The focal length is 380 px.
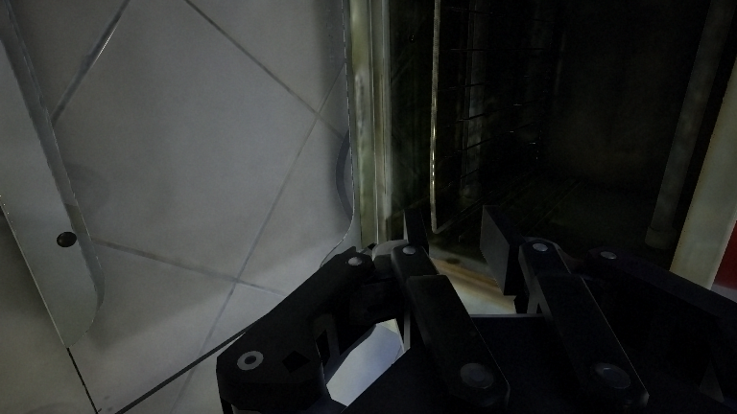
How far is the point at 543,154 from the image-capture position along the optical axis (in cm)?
36.9

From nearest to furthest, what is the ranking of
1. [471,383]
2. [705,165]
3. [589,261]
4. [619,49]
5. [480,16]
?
[471,383] < [589,261] < [705,165] < [480,16] < [619,49]

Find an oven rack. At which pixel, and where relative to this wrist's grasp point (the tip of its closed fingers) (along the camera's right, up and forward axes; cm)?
(447, 224), offset (1.5, -0.3, 7.8)

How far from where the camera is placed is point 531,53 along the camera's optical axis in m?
0.347

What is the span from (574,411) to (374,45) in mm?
202

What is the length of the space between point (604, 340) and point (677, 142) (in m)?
0.196

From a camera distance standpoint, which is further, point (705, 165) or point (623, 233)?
point (623, 233)

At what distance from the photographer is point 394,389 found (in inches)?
3.18

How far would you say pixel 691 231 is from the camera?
15.1cm

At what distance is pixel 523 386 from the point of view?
0.256 feet

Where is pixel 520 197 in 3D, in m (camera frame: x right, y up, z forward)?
(0.128, 0.008, 0.324)

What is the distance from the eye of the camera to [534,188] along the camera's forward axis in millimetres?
350

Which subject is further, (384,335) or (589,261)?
(384,335)

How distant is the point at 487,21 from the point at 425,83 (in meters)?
0.071

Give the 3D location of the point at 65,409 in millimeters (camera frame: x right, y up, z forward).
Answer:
(-134, -90, 170)

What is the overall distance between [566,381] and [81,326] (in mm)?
150

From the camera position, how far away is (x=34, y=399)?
6.31 inches

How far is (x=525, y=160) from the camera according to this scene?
38.3 cm
